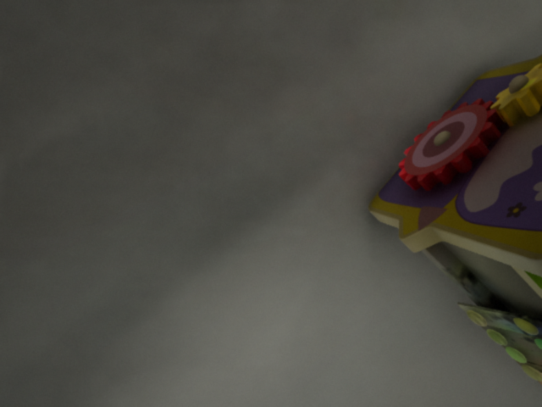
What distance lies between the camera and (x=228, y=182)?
0.237 m

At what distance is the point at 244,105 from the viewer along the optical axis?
23.3cm

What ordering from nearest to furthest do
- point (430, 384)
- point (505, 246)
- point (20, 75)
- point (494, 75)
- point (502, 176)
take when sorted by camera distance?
point (505, 246)
point (502, 176)
point (20, 75)
point (494, 75)
point (430, 384)

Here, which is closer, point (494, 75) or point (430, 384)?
point (494, 75)

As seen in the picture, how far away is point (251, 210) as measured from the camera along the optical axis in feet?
0.793

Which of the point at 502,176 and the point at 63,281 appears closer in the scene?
the point at 502,176

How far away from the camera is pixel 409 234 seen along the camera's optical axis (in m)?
0.198

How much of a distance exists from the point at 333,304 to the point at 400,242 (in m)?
0.060

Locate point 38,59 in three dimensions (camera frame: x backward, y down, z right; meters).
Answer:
(-0.207, -0.073, -0.119)

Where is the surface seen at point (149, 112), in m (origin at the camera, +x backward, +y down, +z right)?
(-0.222, -0.050, -0.067)

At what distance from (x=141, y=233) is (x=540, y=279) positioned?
0.627 feet

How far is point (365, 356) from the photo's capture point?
0.890 feet

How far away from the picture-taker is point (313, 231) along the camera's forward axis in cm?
25.2

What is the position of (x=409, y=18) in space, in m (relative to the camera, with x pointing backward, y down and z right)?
(-0.250, -0.114, 0.085)

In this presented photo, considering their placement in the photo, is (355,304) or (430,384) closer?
(355,304)

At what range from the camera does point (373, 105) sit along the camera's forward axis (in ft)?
0.825

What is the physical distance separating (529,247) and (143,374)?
0.689ft

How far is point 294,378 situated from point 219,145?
0.510ft

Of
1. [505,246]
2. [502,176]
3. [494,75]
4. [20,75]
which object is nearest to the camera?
[505,246]

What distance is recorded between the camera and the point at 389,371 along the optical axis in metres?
0.277

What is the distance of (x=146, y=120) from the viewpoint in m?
0.222

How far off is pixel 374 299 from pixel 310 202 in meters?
0.080

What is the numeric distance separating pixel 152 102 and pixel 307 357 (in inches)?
7.19
